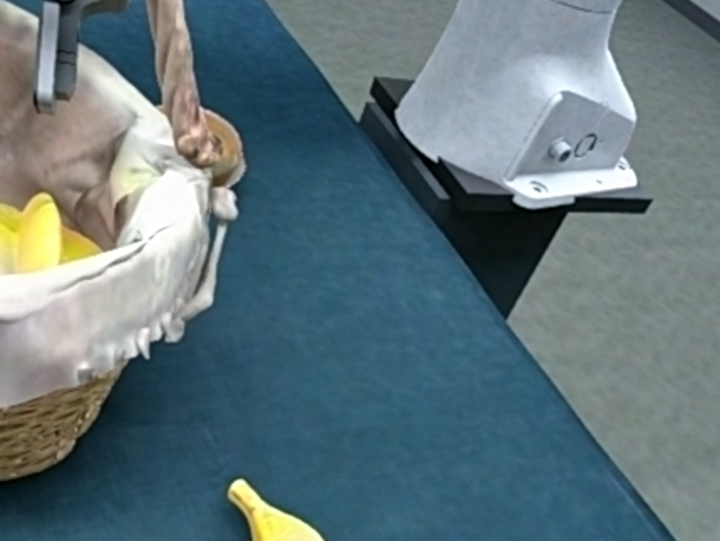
depth to pixel 322,143: 67.8 centimetres
pixel 407,523 distance from lens: 40.7 centimetres
pixel 550,516 depth from viewpoint: 44.1 centimetres
pixel 417,278 range from camera: 57.5 centimetres
